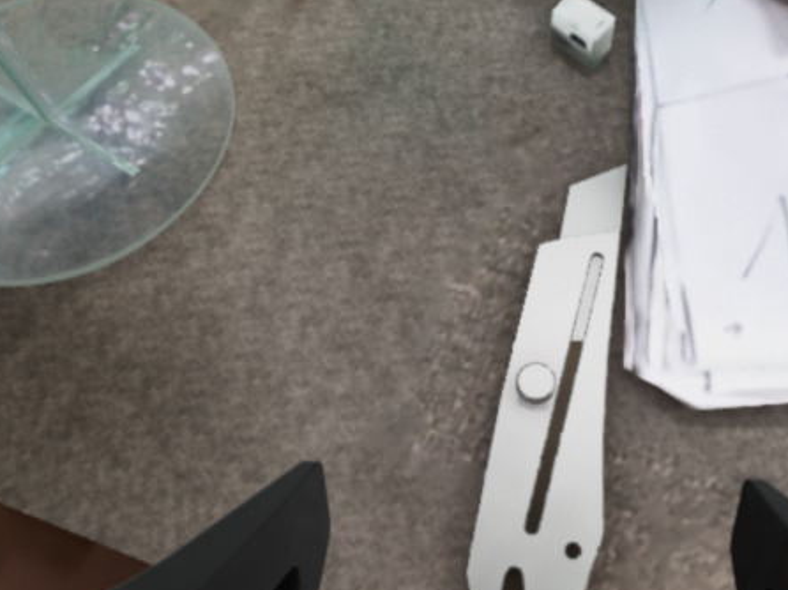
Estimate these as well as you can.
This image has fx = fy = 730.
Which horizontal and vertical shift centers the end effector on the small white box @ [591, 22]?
2.2 cm to the right, then 3.4 cm up

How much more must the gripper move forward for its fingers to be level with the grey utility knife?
13.1 cm

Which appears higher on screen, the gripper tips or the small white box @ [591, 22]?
the small white box @ [591, 22]

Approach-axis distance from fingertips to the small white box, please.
24.5 cm

